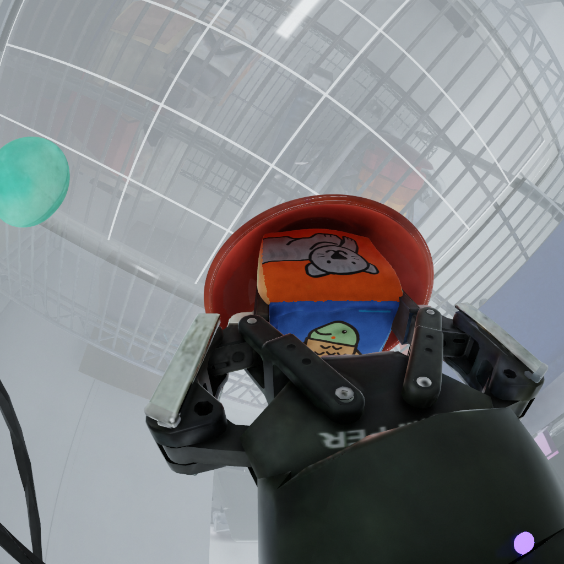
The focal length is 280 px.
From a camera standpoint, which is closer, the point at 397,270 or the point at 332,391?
the point at 332,391

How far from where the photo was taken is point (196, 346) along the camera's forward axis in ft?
0.313

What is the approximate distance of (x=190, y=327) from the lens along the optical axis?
0.107 metres

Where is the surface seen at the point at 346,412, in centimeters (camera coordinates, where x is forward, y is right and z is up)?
(7.0, 1.7, -3.5)

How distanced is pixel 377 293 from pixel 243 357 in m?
0.075

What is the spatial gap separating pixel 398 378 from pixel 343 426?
0.028 m

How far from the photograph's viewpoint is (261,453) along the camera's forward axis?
6.3cm

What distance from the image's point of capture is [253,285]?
22.7cm

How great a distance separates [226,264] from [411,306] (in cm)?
11.3

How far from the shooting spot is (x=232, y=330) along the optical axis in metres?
0.124

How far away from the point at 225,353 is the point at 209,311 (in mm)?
74

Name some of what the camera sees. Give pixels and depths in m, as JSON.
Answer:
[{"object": "green ball", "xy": [37, 199], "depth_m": 0.129}]

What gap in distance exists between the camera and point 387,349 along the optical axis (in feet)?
0.721

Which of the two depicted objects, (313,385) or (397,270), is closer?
(313,385)

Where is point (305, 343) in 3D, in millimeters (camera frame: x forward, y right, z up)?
(156, 13, -34)

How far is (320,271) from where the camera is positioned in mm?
150

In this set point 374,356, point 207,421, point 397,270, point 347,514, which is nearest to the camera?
point 347,514

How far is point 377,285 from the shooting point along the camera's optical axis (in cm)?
14.5
